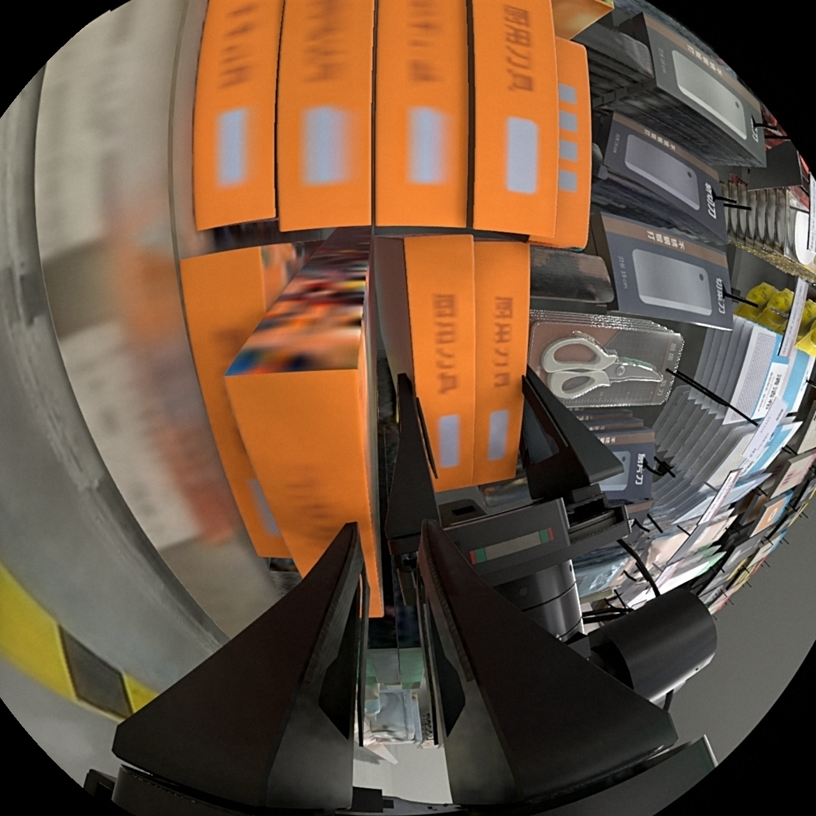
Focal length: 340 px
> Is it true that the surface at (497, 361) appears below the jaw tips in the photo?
no
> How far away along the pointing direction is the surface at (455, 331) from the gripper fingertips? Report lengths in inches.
2.9 inches
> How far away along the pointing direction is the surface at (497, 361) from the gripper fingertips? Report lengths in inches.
3.1 inches
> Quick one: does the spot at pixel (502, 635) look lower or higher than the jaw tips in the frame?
lower
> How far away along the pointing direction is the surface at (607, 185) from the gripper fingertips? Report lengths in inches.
10.9 inches
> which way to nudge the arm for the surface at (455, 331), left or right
right
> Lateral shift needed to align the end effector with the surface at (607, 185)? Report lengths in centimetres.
24.3 centimetres right
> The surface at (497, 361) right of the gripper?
yes
